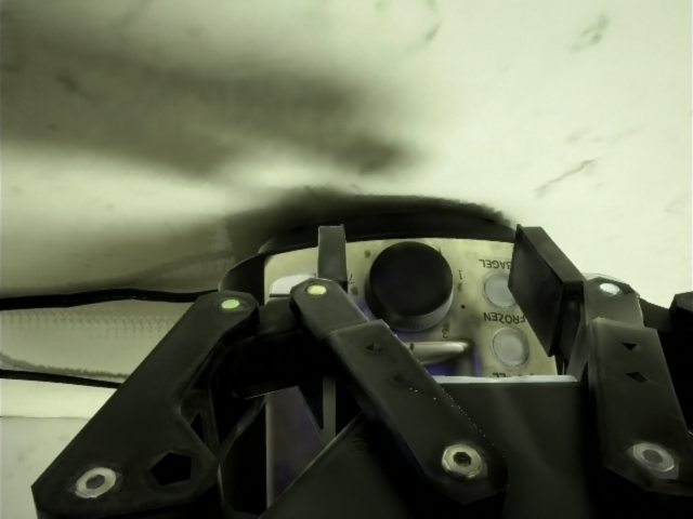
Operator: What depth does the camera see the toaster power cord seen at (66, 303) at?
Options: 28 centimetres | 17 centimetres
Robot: 28 centimetres
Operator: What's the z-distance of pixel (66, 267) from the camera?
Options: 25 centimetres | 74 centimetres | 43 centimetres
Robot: 25 centimetres
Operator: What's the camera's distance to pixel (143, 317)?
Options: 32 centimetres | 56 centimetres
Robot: 32 centimetres
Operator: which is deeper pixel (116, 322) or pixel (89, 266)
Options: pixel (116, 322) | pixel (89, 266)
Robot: pixel (116, 322)
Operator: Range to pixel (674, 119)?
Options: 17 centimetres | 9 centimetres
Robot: 17 centimetres
